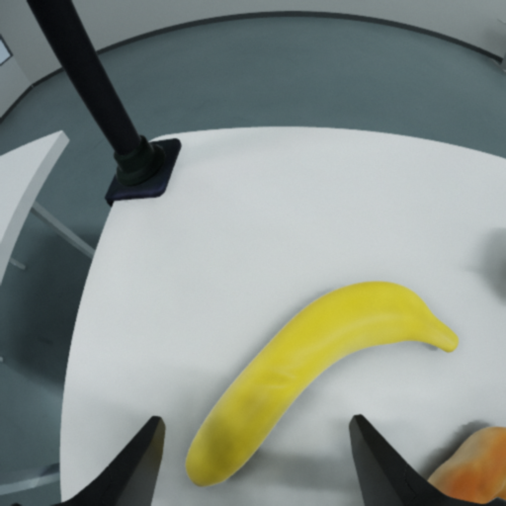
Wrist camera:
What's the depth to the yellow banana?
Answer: 4.8 inches
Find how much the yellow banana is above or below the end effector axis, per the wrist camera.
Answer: up by 0.7 inches
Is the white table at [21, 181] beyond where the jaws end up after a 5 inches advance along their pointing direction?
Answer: yes
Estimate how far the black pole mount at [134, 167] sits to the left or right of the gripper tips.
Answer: left by 4.3 inches
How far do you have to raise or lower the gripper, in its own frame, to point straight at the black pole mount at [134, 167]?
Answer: up by 3.9 inches
